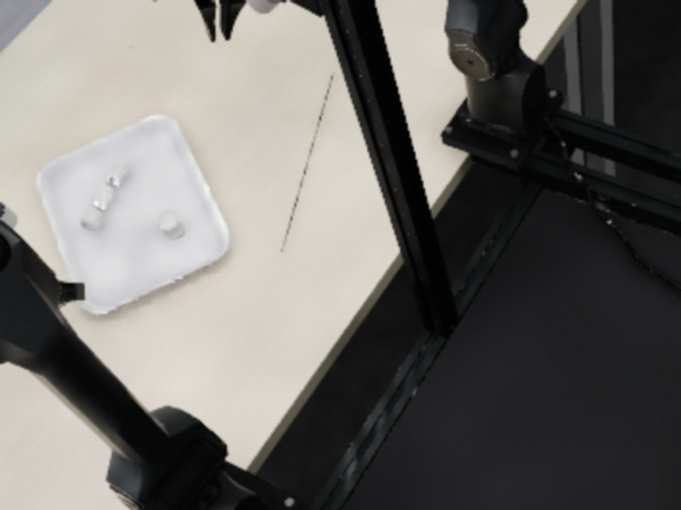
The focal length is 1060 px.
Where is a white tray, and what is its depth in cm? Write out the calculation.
Pixel: (141, 251)
Endpoints: (57, 246), (203, 178)
Size in the image = sqrt((203 - 57)**2 + (246 - 178)**2) = 161 px
Actual size ~ 20.0 cm
Depth = focal length * actual size / size in the image = 1060 * 20.0 / 161 = 131.7 cm
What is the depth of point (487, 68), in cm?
119.9
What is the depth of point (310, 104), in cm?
143.1
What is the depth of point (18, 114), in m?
1.487
